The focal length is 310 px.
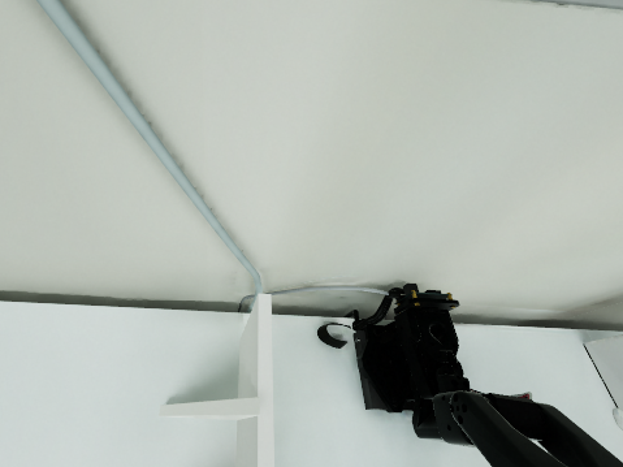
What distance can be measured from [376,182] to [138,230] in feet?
0.657

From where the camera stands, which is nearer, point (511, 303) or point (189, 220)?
point (189, 220)

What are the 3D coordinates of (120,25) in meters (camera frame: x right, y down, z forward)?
(-0.084, -0.092, 0.117)

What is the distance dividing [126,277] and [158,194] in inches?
6.91

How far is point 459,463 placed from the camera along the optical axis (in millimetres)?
365

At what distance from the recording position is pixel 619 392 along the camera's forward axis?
1.483 feet

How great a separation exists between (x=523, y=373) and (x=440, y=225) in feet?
0.861

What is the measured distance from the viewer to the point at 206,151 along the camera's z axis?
185 millimetres

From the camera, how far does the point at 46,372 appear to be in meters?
0.270

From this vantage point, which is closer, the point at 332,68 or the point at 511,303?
the point at 332,68

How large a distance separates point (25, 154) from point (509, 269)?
449 millimetres

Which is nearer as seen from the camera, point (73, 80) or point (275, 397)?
point (73, 80)

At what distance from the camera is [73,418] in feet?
0.860

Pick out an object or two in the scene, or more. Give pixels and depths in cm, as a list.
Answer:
- pale blue cable (112,89): 12.9 cm

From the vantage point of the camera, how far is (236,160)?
7.69 inches

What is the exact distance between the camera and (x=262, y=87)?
156 millimetres

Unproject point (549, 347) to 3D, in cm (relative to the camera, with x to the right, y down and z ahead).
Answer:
(27.5, 14.0, 47.3)

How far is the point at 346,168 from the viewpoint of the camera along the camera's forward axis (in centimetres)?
21.7
